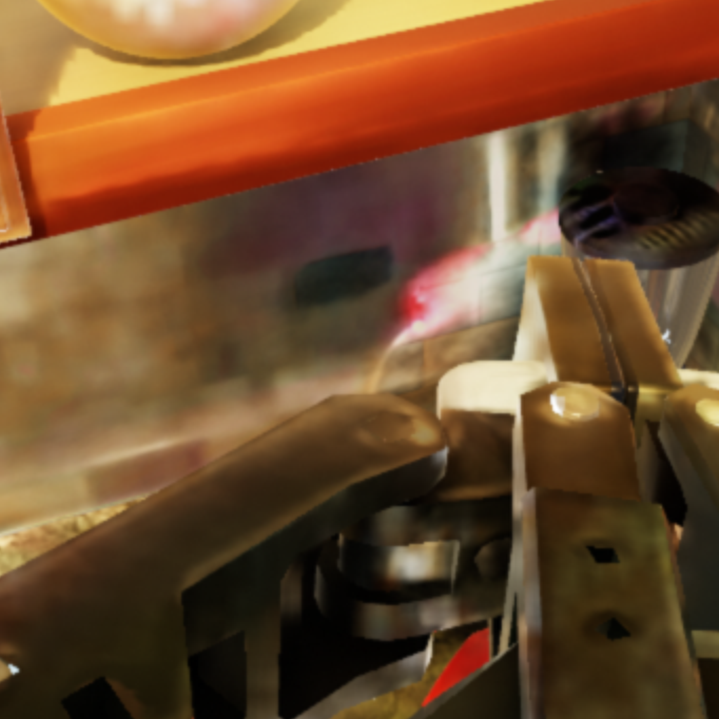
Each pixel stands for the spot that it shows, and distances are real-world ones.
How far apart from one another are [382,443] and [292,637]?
0.86 inches

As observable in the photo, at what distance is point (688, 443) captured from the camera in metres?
0.122

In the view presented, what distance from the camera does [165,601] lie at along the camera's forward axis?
0.317 ft

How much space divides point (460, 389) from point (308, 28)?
341 mm

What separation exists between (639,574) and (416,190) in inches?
33.67

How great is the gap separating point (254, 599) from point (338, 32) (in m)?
0.372

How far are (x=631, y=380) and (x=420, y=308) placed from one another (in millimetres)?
877

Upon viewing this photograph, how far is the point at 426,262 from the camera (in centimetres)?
98.4

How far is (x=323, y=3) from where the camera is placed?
1.549 ft

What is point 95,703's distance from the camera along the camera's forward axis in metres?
0.089

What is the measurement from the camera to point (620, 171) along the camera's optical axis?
0.840 metres

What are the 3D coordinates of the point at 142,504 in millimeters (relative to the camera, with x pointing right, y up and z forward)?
(-18, -12, 107)

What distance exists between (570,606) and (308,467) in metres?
0.031

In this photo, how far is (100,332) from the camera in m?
0.918

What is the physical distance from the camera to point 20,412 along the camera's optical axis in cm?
93.7

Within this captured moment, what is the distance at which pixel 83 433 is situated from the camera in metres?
0.969

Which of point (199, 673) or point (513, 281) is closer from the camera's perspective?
point (199, 673)

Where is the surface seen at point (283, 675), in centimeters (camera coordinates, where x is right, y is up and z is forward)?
(-0.7, -3.0, 12.3)

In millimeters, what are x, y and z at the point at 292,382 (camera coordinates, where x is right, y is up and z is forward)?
(-53, -18, 1010)
